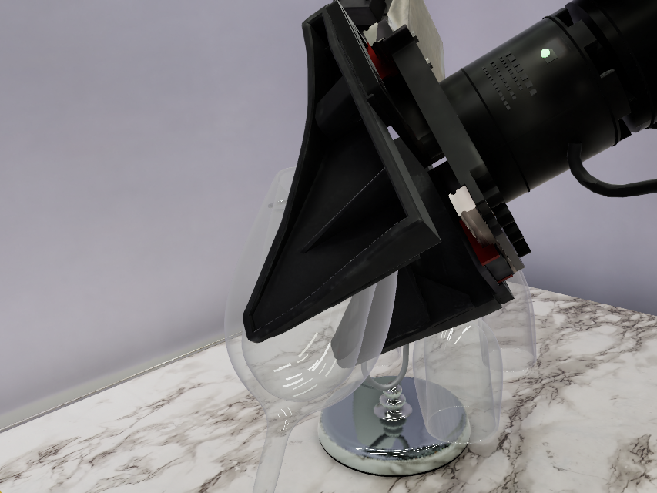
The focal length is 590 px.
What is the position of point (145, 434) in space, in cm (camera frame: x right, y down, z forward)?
(-18.7, 19.2, 60.6)

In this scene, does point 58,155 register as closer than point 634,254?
Yes

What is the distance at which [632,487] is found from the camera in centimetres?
48.7

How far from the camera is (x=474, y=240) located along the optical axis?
228 millimetres

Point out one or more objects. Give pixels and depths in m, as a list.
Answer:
- clear wine glass [457, 360]: 0.428 m

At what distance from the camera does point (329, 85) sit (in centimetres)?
22.7

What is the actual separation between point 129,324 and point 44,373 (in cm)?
10.9

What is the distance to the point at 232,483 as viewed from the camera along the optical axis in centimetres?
52.5

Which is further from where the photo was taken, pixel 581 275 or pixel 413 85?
pixel 581 275

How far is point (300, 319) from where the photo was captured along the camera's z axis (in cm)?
20.9

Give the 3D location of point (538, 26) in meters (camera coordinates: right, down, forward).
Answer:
(0.079, -0.082, 0.218)

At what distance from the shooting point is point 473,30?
963 millimetres

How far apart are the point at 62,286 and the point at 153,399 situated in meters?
0.167

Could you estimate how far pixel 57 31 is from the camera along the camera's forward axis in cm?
63.6

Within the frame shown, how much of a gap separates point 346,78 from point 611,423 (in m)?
0.516

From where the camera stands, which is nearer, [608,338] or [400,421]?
[400,421]

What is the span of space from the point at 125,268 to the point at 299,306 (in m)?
0.584

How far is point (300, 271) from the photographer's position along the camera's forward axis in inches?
8.42
